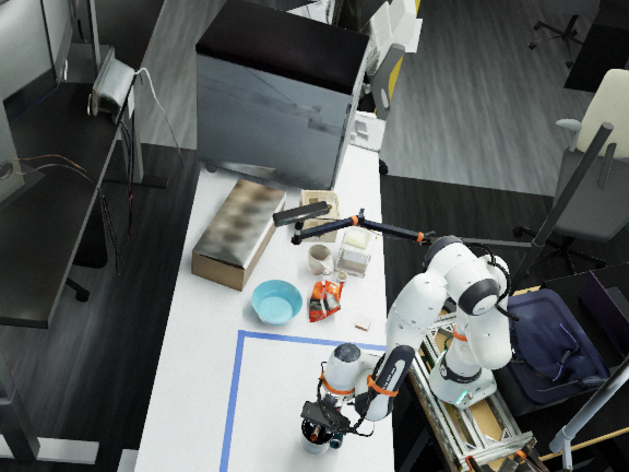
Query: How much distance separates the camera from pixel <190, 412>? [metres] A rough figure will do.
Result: 2.0 meters
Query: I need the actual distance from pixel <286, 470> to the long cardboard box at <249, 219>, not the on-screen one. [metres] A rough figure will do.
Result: 0.9 meters
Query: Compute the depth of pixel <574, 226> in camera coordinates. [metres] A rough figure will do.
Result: 3.1 meters
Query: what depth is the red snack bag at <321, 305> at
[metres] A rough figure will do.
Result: 2.2 meters
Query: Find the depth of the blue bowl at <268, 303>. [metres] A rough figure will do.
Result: 2.3 meters
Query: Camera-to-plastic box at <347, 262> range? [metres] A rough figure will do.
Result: 2.4 meters
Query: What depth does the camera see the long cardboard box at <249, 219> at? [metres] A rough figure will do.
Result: 2.3 meters
